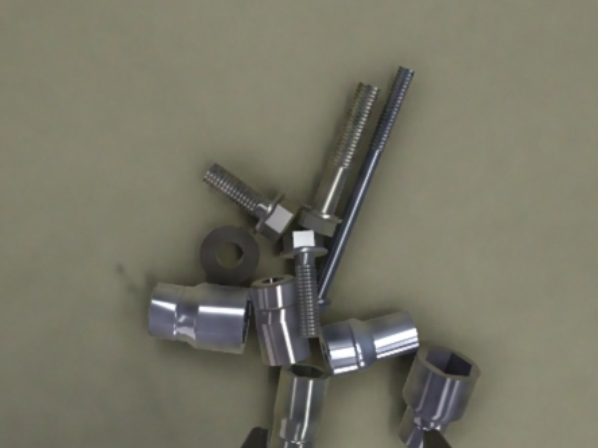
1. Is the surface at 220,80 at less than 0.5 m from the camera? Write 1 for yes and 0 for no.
1
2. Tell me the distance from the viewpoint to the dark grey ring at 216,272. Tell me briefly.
0.262 m, roughly.
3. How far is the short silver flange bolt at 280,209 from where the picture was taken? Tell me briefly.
0.255 m, roughly.
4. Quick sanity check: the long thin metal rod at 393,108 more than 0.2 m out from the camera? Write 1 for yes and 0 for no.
1
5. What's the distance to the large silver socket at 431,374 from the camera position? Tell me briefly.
Roughly 0.258 m.
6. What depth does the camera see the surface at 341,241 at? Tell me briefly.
Looks like 0.263 m.
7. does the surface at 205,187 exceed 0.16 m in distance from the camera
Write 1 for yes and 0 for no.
1
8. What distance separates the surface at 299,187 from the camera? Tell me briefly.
0.266 m from the camera.
